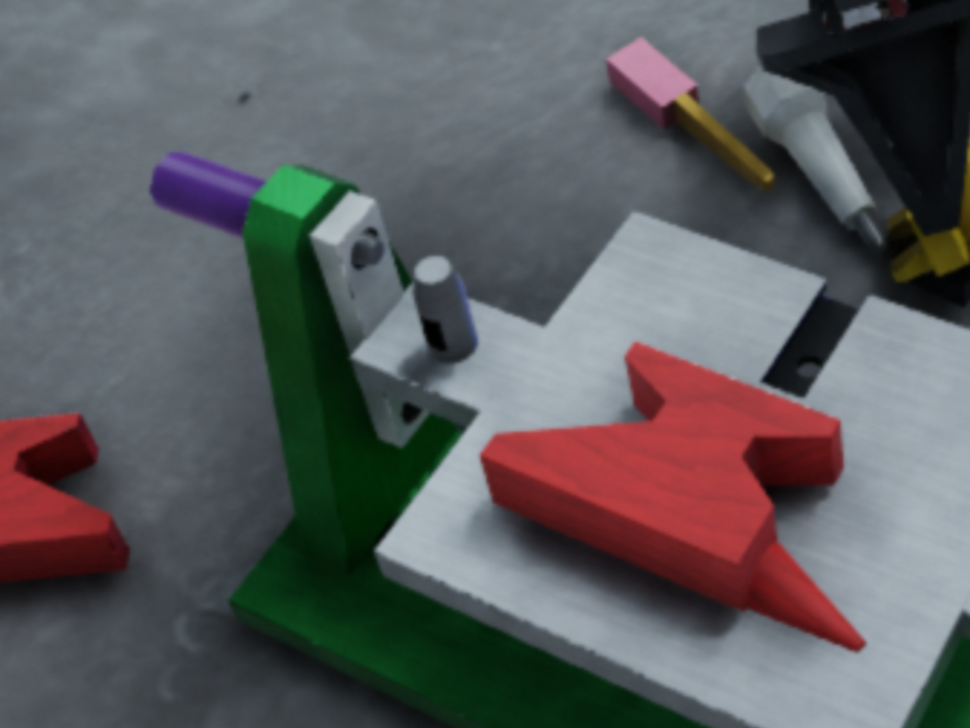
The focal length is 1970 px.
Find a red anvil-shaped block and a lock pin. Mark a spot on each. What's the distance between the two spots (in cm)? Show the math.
Red anvil-shaped block: at (628, 496), depth: about 41.5 cm
Lock pin: at (177, 174), depth: about 47.6 cm
Difference across the image: about 13.1 cm
Depth difference = 47.6 - 41.5 = 6.1 cm
Straight-line distance = sqrt(difference across the image^2 + depth difference^2) = sqrt(13.1^2 + 6.1^2) = 14.5 cm
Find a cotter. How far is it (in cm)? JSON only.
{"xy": [651, 73], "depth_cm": 64.3}
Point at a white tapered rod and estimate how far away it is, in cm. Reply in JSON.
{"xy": [833, 179], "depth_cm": 60.2}
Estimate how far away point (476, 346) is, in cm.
47.0
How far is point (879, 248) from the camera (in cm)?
59.1
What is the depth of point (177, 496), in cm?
55.4
